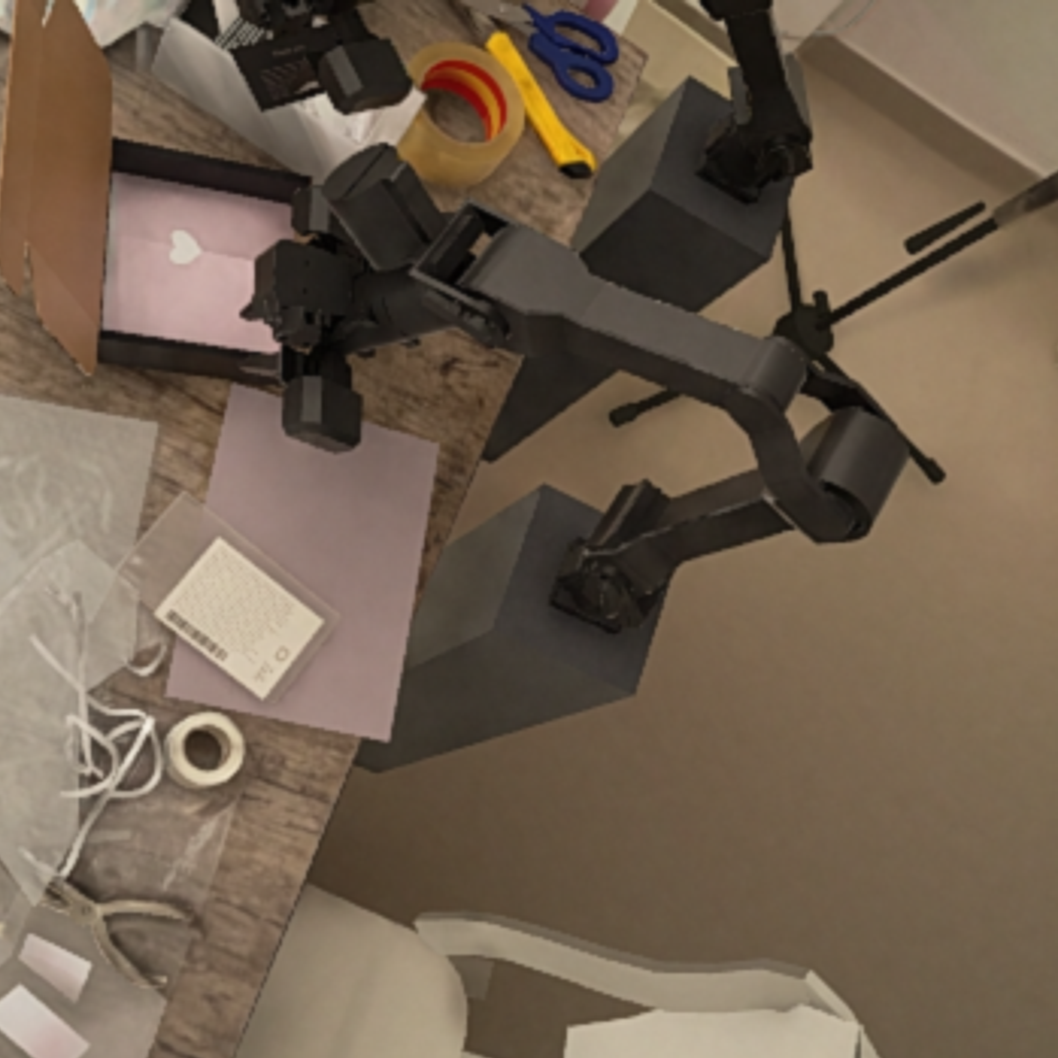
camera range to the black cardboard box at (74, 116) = 1.05 m
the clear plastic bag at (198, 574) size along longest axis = 0.15 m
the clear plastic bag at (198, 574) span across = 0.09 m
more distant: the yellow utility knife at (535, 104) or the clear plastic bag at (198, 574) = The yellow utility knife
